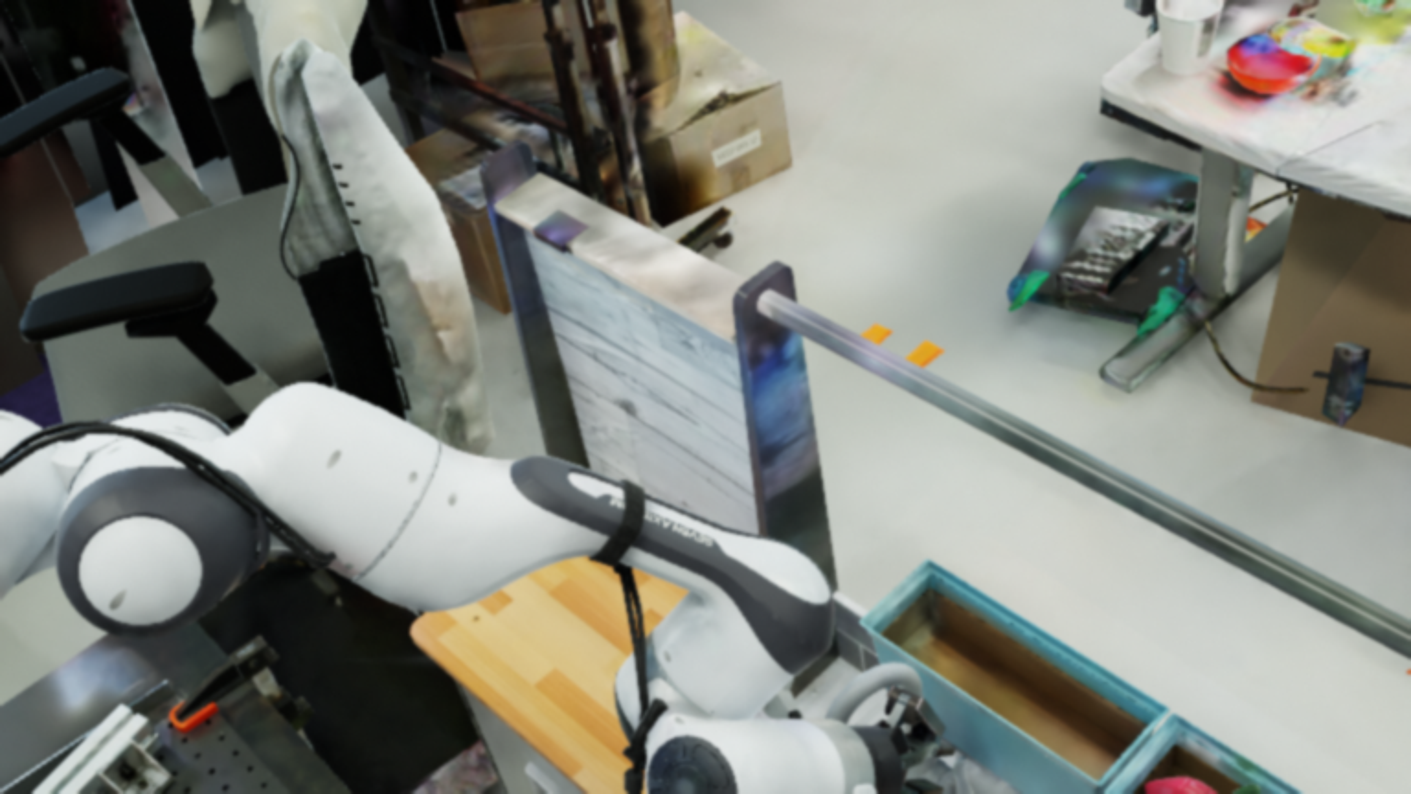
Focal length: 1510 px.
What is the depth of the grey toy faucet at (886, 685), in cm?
133.1
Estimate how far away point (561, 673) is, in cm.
158.7
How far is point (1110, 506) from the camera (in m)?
2.388
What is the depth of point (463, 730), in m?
2.083
